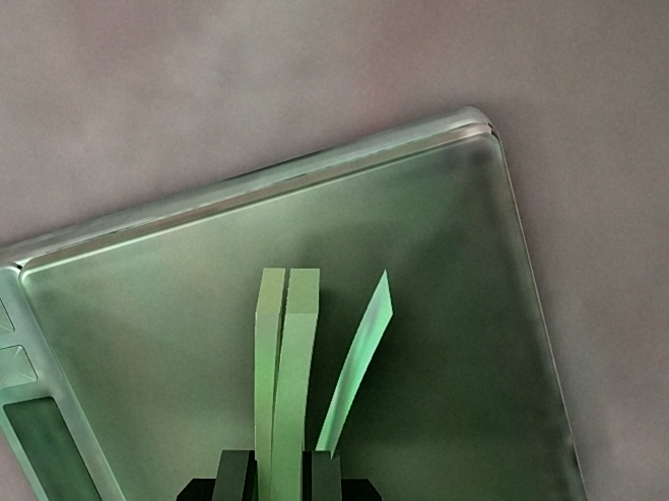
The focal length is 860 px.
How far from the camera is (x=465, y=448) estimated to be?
7.39 inches

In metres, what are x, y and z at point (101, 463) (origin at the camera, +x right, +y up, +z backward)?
(-0.053, -0.049, -0.194)

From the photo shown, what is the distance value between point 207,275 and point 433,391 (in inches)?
2.12

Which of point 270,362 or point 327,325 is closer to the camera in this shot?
point 270,362

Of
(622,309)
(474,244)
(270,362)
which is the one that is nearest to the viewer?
(270,362)

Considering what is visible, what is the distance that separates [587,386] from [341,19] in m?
0.10

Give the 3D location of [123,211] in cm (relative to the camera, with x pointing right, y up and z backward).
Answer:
(-4.6, 0.8, -18.6)

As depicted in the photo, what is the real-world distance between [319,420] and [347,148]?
59 millimetres

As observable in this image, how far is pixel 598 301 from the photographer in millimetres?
196

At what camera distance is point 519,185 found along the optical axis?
186mm

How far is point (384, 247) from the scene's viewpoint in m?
0.17

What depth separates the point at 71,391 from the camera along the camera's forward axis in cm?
18.3

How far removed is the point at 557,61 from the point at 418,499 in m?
0.10

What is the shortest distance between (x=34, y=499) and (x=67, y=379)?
54mm

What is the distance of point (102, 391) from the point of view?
0.598 feet

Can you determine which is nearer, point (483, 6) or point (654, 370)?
point (483, 6)

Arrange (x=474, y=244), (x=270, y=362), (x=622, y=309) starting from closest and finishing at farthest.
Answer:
(x=270, y=362) → (x=474, y=244) → (x=622, y=309)

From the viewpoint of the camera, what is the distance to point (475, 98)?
17.9cm

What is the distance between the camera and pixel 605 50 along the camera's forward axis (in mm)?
175

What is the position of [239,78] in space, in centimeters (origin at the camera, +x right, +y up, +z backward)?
(-2.0, 3.5, -17.7)

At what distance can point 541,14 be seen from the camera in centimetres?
17.2

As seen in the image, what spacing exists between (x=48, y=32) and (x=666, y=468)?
17.6 centimetres

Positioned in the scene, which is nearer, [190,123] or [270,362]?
[270,362]
